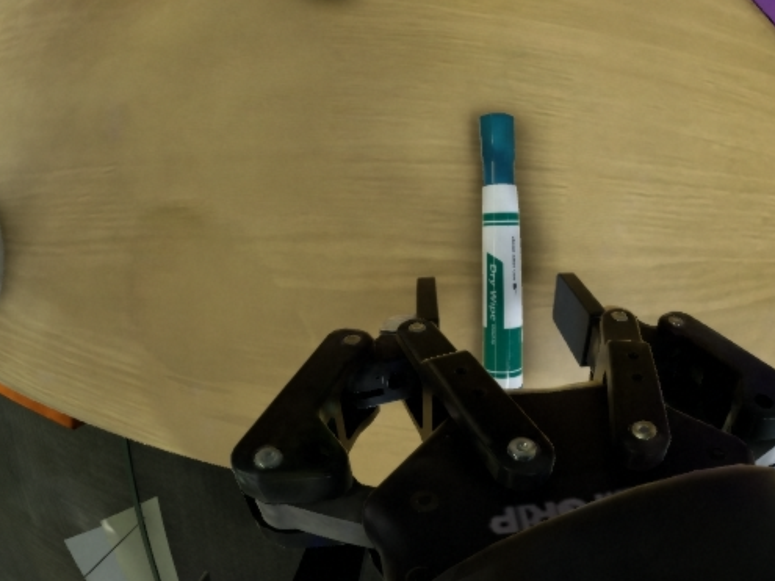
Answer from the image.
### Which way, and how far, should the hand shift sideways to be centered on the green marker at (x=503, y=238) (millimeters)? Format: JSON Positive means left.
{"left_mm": -7}

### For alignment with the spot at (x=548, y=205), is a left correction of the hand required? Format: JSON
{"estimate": false}

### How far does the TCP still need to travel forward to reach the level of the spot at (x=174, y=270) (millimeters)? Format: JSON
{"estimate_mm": 40}

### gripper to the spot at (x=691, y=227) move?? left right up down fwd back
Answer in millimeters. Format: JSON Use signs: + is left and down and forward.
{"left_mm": -118, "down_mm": -17, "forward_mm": 37}

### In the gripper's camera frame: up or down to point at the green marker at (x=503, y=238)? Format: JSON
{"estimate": "up"}

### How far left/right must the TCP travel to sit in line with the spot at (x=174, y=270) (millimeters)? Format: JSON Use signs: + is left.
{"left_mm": 164}

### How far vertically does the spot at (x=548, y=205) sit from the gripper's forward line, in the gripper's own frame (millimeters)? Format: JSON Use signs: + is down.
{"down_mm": -26}

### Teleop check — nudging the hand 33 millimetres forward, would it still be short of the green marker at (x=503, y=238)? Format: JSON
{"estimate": false}

